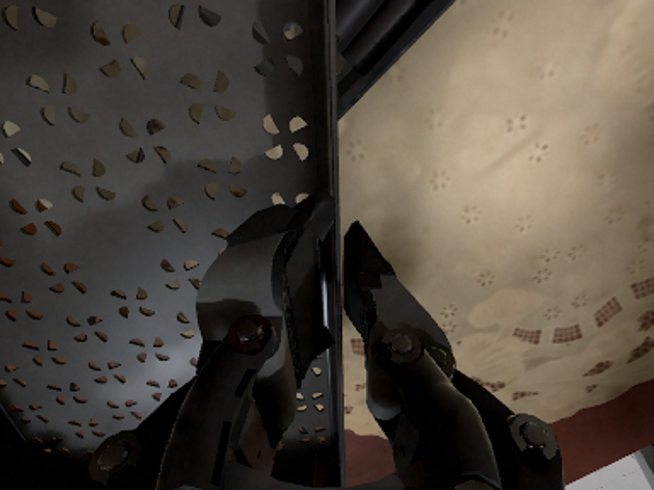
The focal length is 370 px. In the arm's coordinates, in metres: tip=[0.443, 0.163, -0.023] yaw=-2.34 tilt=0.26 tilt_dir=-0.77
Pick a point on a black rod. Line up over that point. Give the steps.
Black rod: pixel (394, 14)
Spot straight below the gripper: (335, 175)
Error right in the image ~ 0.024 m
Error up in the image ~ 0.070 m
Image right, in the arm's axes = (cos(yaw), sin(yaw)) = (cos(-2.34), sin(-2.34)) = (-0.696, -0.718)
Image up, in the arm's axes = (-sin(yaw), cos(yaw)) = (0.718, -0.696)
Move = error right * image right + error up * image up = 0.024 * (-0.696, -0.718) + 0.070 * (0.718, -0.696) = (0.034, -0.066) m
New position = tip + move = (0.443, 0.163) + (0.034, -0.066) = (0.477, 0.097) m
Distance to move = sqrt(0.034**2 + (-0.066)**2) = 0.074 m
Lined up before moving (within 0.02 m)? 0.074 >= 0.02, so no
